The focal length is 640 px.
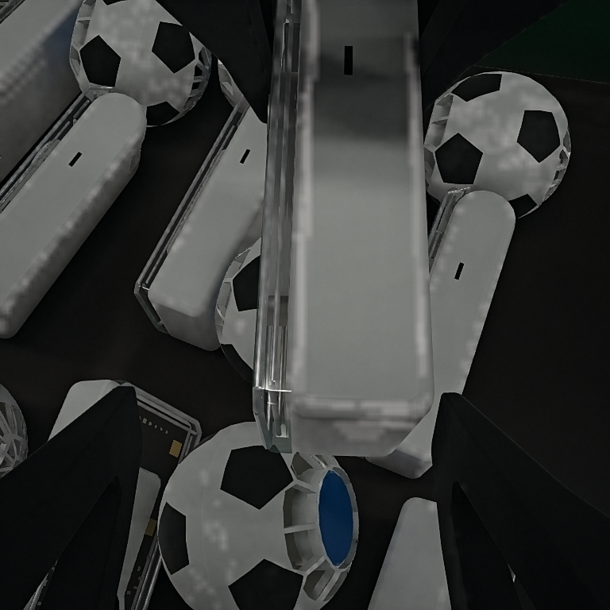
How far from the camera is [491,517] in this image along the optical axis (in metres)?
0.08

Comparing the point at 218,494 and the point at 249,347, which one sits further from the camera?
the point at 249,347

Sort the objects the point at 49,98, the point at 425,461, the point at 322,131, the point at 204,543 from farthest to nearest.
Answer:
the point at 49,98 > the point at 425,461 > the point at 204,543 > the point at 322,131

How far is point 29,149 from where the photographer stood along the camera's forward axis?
1.031ft

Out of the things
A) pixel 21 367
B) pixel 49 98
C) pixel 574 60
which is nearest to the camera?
pixel 21 367

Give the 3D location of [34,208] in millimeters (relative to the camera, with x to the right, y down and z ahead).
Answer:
(-103, -37, 245)

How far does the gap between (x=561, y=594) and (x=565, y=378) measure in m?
0.22

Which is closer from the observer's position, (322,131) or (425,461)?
(322,131)

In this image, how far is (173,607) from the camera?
22.5 cm

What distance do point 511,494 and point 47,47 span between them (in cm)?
29.3

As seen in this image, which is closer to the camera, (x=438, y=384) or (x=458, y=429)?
(x=458, y=429)

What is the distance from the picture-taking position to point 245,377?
0.23 meters

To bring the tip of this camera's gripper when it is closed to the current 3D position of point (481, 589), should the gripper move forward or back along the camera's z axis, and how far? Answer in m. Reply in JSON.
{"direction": "back", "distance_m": 0.018}

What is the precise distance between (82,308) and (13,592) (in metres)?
0.22

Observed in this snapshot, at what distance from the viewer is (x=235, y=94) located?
0.952 feet

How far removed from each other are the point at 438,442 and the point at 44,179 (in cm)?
19.9

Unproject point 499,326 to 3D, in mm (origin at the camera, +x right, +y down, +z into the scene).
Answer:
(84, 9, 275)

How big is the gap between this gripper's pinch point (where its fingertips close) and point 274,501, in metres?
0.08

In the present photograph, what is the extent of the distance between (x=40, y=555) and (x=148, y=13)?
25.2cm

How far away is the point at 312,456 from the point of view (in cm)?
19.6

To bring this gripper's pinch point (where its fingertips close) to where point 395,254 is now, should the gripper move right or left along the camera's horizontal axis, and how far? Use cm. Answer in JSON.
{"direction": "right", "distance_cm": 1.8}

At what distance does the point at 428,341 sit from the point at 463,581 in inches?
1.43

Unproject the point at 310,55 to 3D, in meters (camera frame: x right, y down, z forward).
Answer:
(0.001, -0.048, 0.125)

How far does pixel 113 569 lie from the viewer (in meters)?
0.10

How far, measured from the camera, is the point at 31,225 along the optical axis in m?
0.24

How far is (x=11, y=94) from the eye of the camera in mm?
281

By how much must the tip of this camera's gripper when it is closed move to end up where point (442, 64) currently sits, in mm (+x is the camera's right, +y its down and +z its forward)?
(28, -63, 6)
